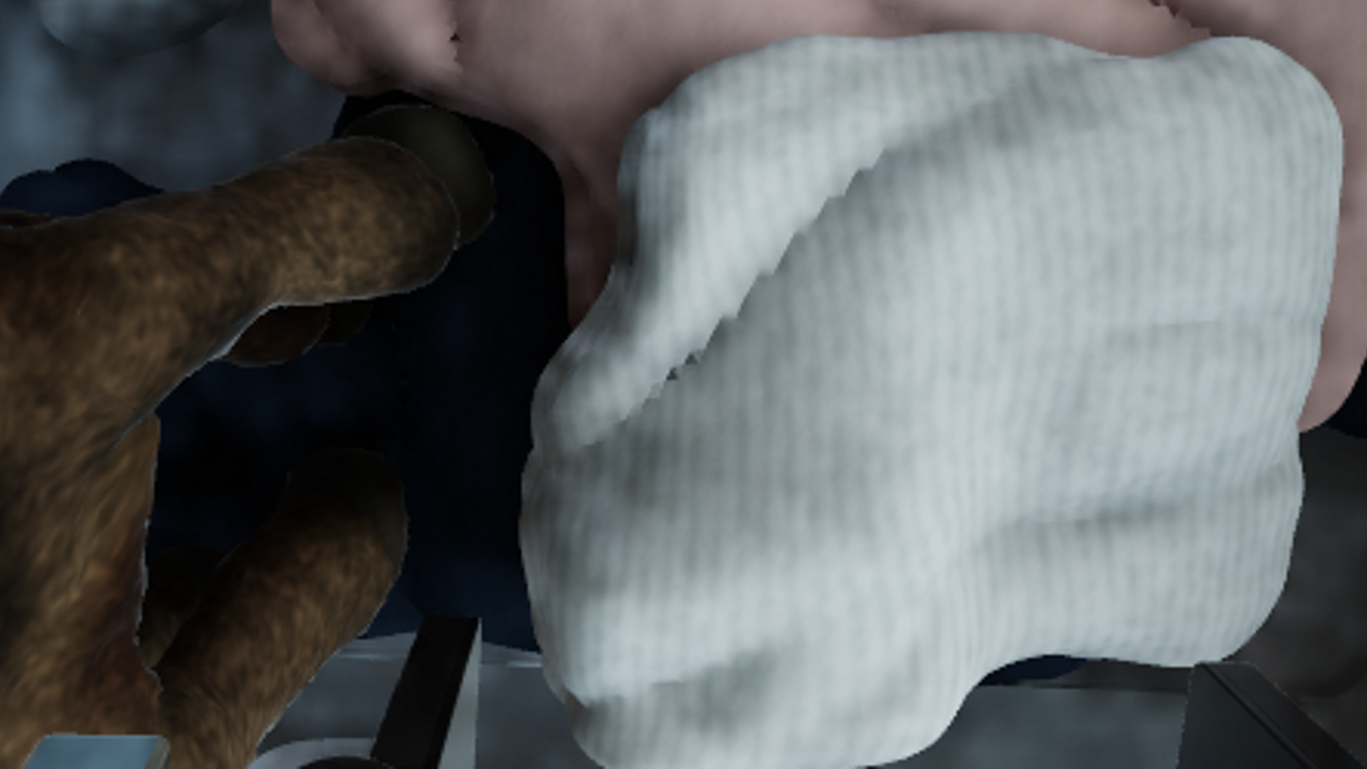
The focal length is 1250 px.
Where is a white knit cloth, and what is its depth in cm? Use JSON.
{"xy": [853, 449], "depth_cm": 20.5}
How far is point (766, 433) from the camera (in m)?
0.206
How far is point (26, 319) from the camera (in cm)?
17.1
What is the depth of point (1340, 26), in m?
0.238
